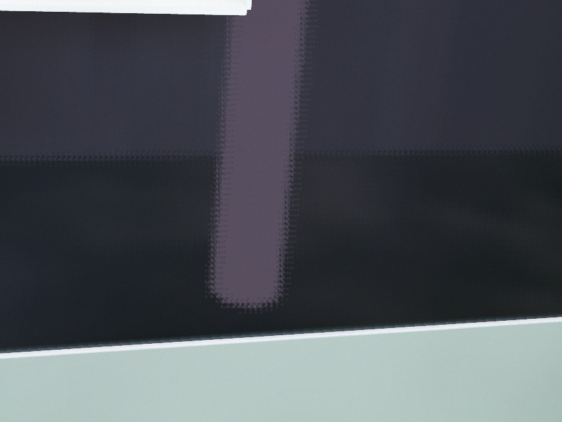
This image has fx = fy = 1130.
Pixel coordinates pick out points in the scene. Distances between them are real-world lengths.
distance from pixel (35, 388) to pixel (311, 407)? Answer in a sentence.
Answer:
My estimate is 26 cm.
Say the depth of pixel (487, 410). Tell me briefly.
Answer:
Roughly 114 cm from the viewpoint.
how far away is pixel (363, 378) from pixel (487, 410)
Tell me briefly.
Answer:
Somewhere around 15 cm.
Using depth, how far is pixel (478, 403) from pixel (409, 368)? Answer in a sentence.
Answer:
It's about 9 cm.
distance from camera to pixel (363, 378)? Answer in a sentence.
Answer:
It's about 109 cm away.
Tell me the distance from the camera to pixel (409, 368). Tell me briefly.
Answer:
110 cm.
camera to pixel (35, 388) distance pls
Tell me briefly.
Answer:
About 100 cm.
